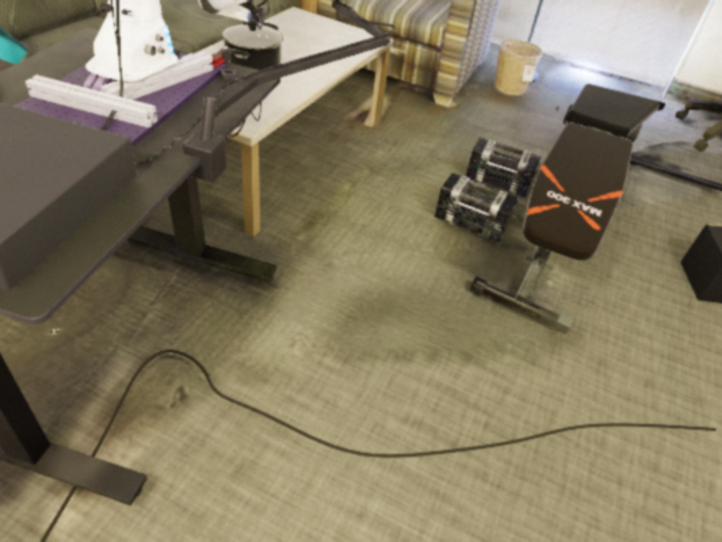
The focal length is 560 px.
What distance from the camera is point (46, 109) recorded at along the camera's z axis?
129.3cm

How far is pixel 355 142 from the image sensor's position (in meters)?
2.781

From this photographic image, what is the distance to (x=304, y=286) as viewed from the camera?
2.042m

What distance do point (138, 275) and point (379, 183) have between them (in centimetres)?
111.0

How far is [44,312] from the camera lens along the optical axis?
890mm

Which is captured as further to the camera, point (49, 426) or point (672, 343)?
point (672, 343)

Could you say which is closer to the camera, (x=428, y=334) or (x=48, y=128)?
(x=48, y=128)

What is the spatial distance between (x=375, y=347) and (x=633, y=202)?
1593 mm

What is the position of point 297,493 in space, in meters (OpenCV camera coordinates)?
(-0.168, 0.590, 1.495)

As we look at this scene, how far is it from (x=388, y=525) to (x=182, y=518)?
20.51 inches

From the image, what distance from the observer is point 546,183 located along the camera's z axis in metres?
1.965

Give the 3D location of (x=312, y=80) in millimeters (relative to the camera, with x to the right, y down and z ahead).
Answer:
(-193, -758, 2246)

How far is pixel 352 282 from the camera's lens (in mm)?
2082

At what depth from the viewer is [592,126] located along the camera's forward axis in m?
2.380

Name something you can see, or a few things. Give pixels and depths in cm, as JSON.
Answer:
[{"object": "dumbbell", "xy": [451, 190], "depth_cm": 229.9}]

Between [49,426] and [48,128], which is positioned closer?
[48,128]

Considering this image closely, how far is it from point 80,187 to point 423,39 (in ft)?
7.736

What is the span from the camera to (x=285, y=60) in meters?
2.351
